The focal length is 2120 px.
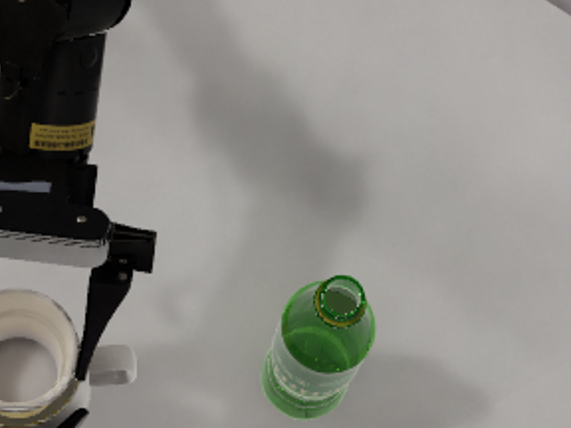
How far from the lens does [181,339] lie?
1.510 meters

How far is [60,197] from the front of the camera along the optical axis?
1.139 metres

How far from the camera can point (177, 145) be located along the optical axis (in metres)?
1.552

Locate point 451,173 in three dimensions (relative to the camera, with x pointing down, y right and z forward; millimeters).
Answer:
(-30, 122, 1566)

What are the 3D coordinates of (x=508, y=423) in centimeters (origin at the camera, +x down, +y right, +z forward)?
(15.0, 16.0, 151.6)

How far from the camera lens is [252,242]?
1.536 m

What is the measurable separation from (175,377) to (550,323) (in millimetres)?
276

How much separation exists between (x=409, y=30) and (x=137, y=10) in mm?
204

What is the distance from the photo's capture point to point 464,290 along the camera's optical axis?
1.541 meters

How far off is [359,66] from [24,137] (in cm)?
46.3

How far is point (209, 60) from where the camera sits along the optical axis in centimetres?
157.3

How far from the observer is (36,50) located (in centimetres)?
114.9

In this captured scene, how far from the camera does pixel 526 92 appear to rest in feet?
5.218
